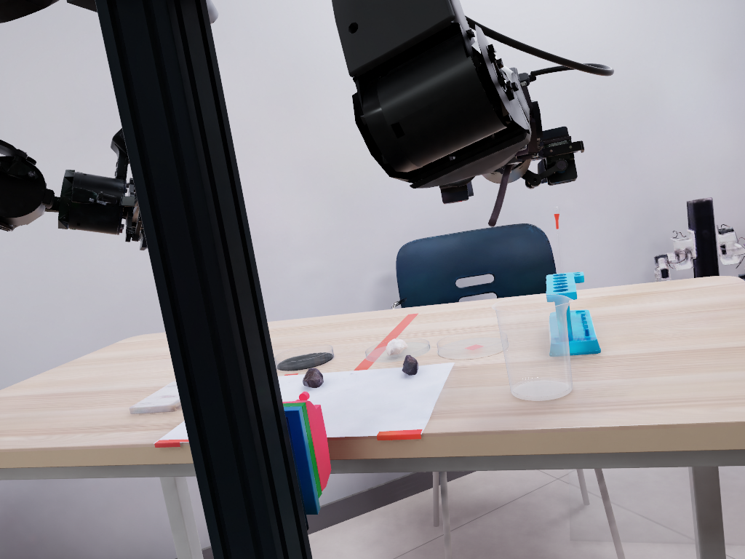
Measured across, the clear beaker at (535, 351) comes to 6.4 cm.
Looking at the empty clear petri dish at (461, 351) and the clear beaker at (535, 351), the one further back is the empty clear petri dish.
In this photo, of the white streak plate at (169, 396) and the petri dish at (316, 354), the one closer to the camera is the white streak plate.
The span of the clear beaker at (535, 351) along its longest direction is 11.6 cm.
